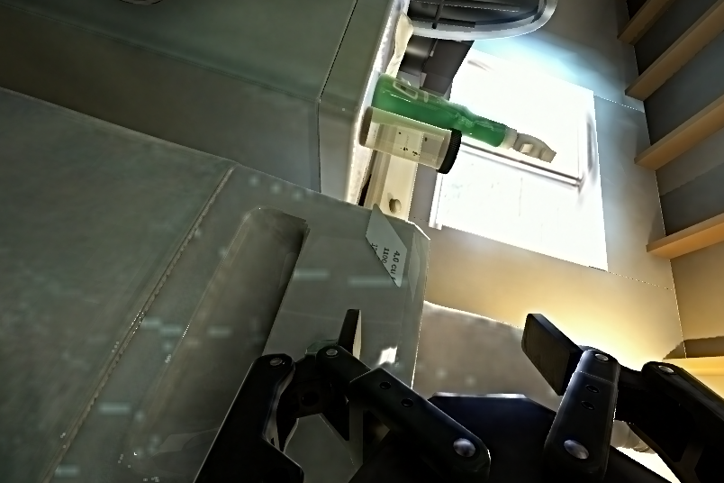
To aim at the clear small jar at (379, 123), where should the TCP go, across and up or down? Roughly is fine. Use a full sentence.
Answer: The lateral and vertical move bringing the gripper in line with the clear small jar at (379, 123) is 1 in left and 5 in up.
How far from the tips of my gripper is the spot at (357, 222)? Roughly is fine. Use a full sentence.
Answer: The gap from the gripper tips to the spot at (357, 222) is around 4 in.
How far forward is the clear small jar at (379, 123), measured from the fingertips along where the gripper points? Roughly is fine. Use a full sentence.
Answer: For the fingertips to be even with the clear small jar at (379, 123), the arm must advance 8 in.
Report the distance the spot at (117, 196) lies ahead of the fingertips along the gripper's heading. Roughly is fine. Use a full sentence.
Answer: In the pointing direction, the distance still to close between the jaws and the spot at (117, 196) is 1 in.
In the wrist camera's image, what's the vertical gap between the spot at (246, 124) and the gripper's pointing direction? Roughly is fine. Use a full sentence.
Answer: Looking through the wrist camera, the vertical separation between the gripper's forward line and the spot at (246, 124) is 5 in up.
